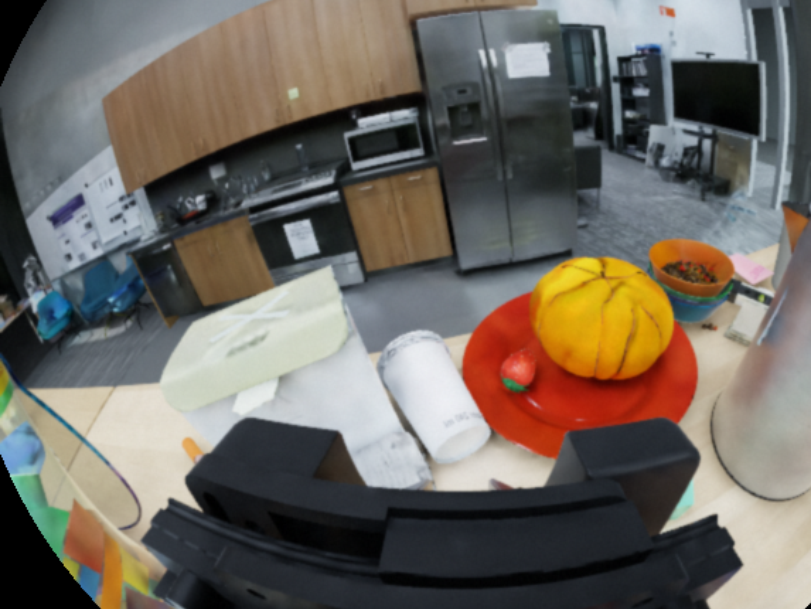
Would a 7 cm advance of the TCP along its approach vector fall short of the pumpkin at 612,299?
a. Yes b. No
a. Yes
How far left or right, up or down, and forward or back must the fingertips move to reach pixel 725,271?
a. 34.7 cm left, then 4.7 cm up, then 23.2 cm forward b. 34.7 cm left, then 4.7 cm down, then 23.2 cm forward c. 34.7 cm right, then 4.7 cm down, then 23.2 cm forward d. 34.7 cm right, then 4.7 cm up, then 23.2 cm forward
d. 34.7 cm right, then 4.7 cm up, then 23.2 cm forward
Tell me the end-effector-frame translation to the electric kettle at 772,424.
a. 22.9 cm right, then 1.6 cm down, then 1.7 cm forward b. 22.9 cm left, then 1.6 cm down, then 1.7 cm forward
a. 22.9 cm right, then 1.6 cm down, then 1.7 cm forward
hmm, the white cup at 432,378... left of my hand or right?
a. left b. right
a. left
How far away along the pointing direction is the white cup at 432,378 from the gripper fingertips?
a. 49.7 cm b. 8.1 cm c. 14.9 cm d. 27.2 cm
c. 14.9 cm
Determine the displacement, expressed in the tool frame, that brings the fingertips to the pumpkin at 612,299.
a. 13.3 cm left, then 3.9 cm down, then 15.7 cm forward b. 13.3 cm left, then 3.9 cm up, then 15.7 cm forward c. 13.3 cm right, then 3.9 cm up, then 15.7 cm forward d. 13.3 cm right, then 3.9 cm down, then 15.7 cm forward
c. 13.3 cm right, then 3.9 cm up, then 15.7 cm forward
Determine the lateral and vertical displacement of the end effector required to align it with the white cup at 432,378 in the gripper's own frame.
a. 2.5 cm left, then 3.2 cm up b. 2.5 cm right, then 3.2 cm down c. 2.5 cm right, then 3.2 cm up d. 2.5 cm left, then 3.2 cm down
d. 2.5 cm left, then 3.2 cm down
